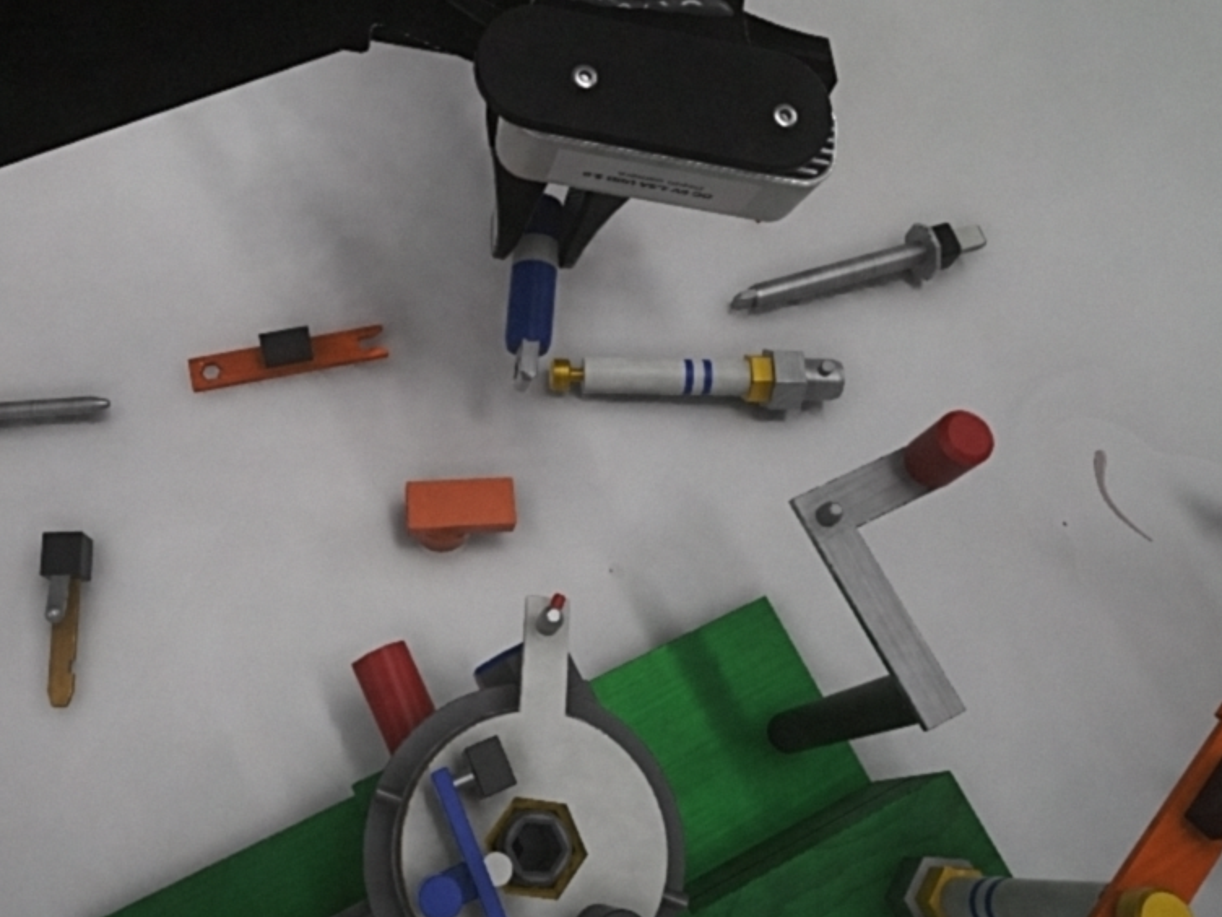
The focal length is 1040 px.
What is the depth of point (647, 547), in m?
0.382
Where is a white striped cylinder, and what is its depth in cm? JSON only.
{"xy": [782, 378], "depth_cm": 38.5}
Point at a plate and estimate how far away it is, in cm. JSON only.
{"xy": [455, 800], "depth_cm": 22.9}
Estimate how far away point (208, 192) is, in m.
0.416
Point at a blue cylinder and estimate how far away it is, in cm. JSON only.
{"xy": [533, 293], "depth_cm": 35.2}
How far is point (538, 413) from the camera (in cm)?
39.6
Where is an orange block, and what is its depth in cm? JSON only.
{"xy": [433, 521], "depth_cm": 35.3}
